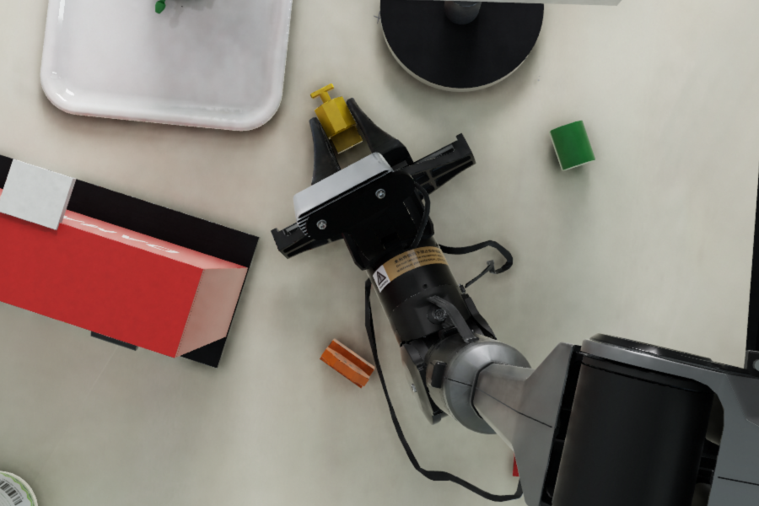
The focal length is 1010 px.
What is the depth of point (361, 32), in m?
0.826
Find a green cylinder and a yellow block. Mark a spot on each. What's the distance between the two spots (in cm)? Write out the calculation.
Green cylinder: pixel (574, 137), depth: about 78.9 cm
Yellow block: pixel (330, 110), depth: about 79.8 cm
Offset in the image plane: about 19.2 cm
Depth offset = 79.8 - 78.9 = 0.9 cm
Straight-line distance = sqrt(offset in the image plane^2 + depth offset^2) = sqrt(19.2^2 + 0.9^2) = 19.2 cm
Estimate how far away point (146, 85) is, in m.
0.827
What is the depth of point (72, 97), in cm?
82.5
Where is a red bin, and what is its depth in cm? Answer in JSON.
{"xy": [25, 237], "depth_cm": 63.2}
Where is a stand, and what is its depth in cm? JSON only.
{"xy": [487, 53], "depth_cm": 80.2}
